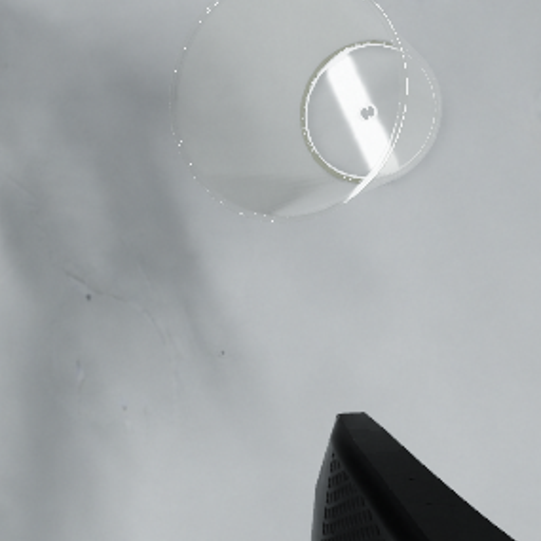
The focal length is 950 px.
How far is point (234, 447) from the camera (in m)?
0.41
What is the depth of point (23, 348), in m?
0.46
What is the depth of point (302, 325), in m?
0.39
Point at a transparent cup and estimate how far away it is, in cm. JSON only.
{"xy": [340, 92], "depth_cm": 36.9}
